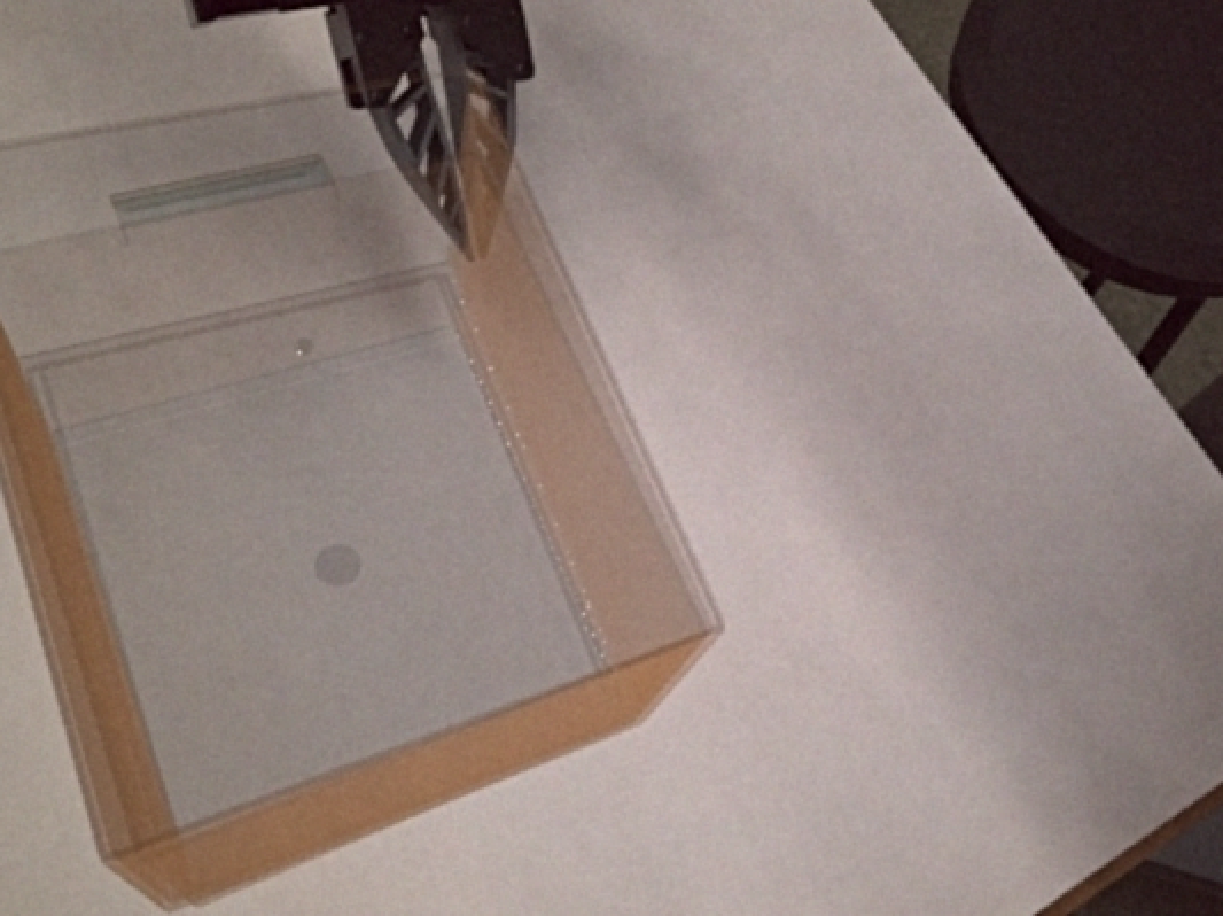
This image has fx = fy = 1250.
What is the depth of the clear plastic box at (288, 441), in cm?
34.5
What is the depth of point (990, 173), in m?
0.583
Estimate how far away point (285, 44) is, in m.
0.517
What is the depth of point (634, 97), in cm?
55.1
